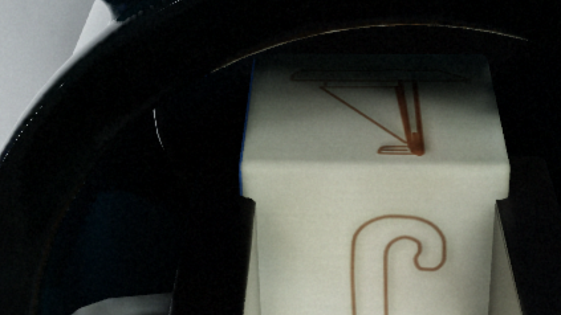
Comparing how far the wooden letter cube located at 378,248 and the spot at 102,164 are from the camera, the farther is the spot at 102,164.
Comparing how far the spot at 332,307 and the spot at 97,213 are from the camera, the farther is the spot at 97,213.
The vector from the spot at 97,213 to the wooden letter cube located at 378,248 has a length of 5.6 cm.
Along the camera's viewing axis, the spot at 64,175 is 15.6 cm out.
Seen from the camera, the spot at 215,164 lies at a depth of 16.5 cm.
The depth of the spot at 402,86 is 17.2 cm.
Looking through the camera, the spot at 508,180 is about 15.6 cm away.
